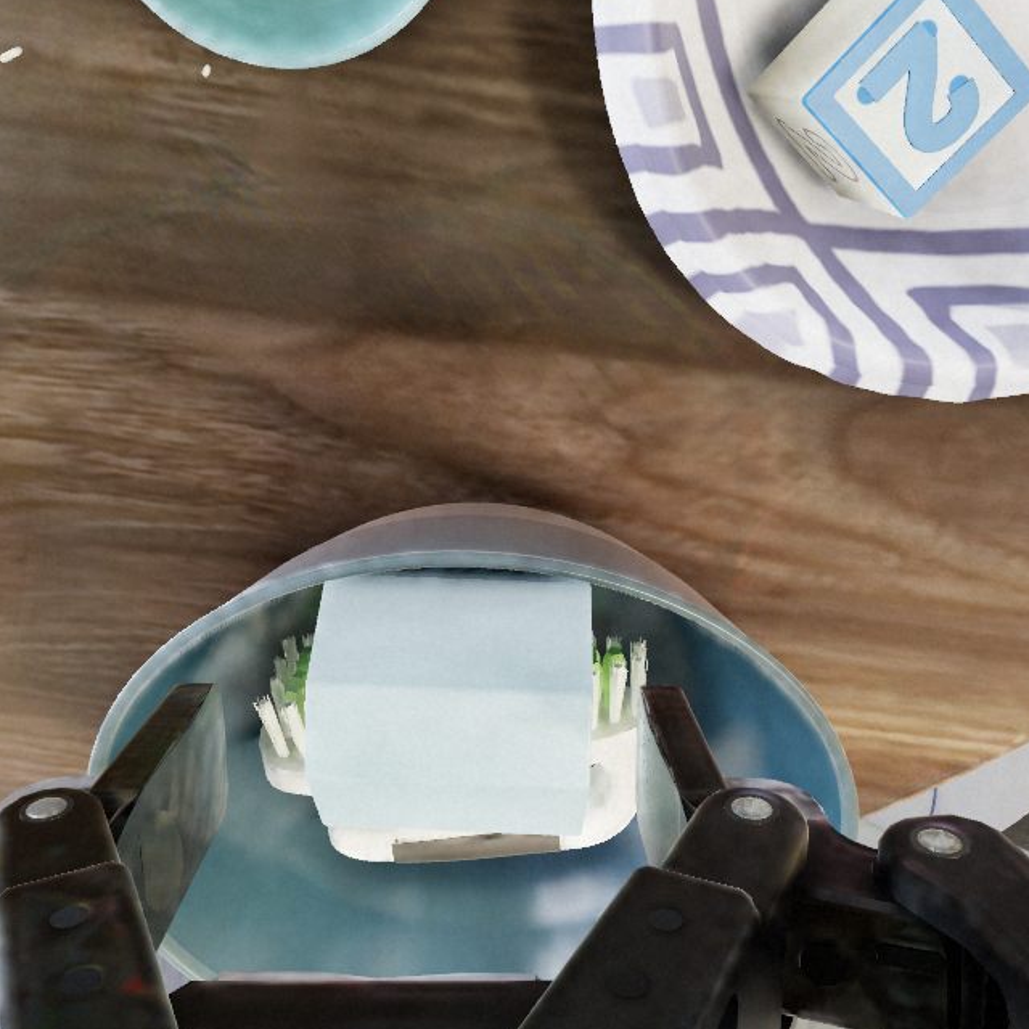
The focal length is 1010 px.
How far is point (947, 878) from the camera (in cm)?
10.0
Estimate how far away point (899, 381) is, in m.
0.198
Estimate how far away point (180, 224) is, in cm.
22.3
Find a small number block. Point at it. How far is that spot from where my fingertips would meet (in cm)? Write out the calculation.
Where the fingertips would meet: at (431, 732), depth ≈ 16.5 cm
Small number block: at (907, 53), depth ≈ 16.8 cm
Ahead = object depth - fingertip depth = 16.8 - 16.5 = 0.3 cm
Right of the fingertips ≈ 7.9 cm
Down from the fingertips ≈ -11.2 cm
Straight-line distance = √(ahead² + right² + down²) = √(0.3² + 7.9² + (-11.2)²) = 13.7 cm
